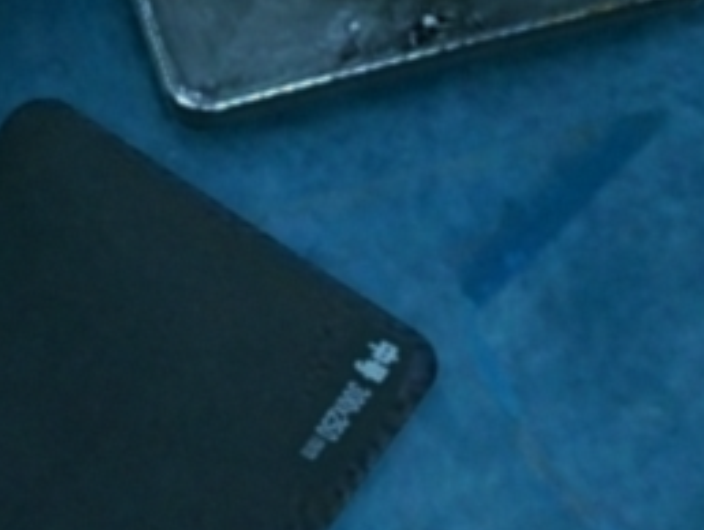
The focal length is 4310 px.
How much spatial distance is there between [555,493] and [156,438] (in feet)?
0.630

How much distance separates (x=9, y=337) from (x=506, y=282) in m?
0.244

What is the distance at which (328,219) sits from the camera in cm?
210.8

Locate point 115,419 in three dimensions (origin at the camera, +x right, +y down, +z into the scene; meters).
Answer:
(-0.112, 0.073, 2.051)

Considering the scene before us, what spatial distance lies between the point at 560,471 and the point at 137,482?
0.666 feet

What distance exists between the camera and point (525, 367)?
6.842 ft

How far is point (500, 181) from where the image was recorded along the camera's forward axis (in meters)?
2.125

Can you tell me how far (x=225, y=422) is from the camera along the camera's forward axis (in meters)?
2.056

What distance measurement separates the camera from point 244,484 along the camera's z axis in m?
2.044

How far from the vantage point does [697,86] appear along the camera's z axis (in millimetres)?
2157

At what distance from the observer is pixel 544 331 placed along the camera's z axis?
209.4 centimetres

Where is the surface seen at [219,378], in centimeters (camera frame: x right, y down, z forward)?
(-6.3, 5.4, 206.5)

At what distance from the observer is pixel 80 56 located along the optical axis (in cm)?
213.2

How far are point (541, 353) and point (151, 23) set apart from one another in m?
0.249

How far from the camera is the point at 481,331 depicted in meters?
2.091

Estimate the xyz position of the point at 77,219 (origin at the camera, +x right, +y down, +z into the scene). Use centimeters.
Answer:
(-13.3, -2.2, 209.2)
